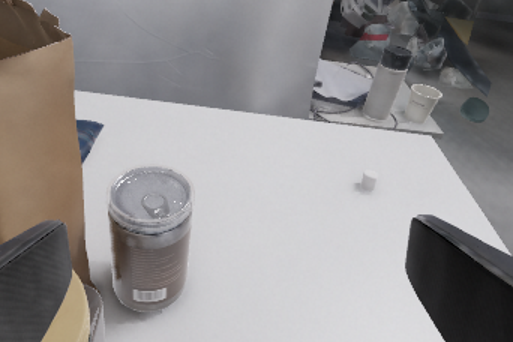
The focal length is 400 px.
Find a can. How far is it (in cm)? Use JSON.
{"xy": [152, 200], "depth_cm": 32.3}
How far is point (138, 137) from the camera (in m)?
0.602
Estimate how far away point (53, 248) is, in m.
0.112
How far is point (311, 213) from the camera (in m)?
0.507
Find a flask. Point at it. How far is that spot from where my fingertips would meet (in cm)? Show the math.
Where the fingertips would meet: at (239, 242), depth ≈ 12.4 cm
Flask: at (383, 99), depth ≈ 99.7 cm
Forward = object depth − fingertip depth = 99.7 − 12.4 = 87.3 cm
Right of the fingertips ≈ 37.8 cm
Down from the fingertips ≈ -12.1 cm
Distance = √(forward² + right² + down²) = √(87.3² + 37.8² + (-12.1)²) = 95.9 cm
